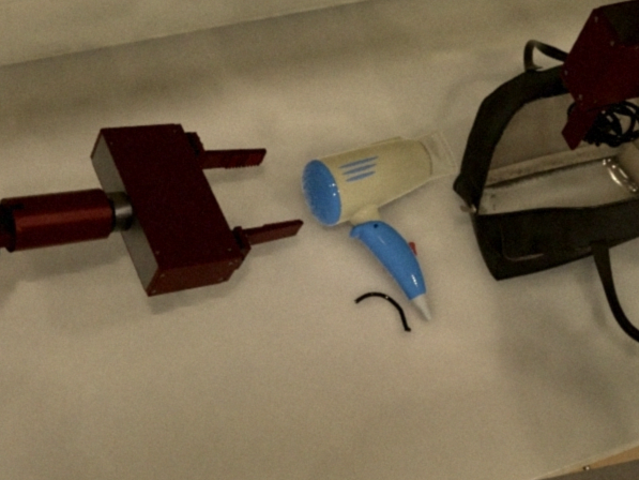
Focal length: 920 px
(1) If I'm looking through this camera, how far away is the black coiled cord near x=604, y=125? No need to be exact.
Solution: Looks like 89 cm.
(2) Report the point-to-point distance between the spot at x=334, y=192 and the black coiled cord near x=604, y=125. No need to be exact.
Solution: ~28 cm
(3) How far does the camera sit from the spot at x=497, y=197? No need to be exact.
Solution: Depth: 103 cm.
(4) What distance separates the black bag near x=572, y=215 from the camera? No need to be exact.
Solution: That's 88 cm.
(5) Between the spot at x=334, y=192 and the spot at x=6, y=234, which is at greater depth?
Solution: The spot at x=334, y=192 is deeper.
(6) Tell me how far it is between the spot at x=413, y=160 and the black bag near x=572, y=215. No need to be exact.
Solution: Approximately 19 cm.
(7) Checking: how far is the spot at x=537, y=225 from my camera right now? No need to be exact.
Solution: Roughly 90 cm.
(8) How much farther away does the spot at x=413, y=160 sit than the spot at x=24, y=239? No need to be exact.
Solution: Estimated 22 cm.
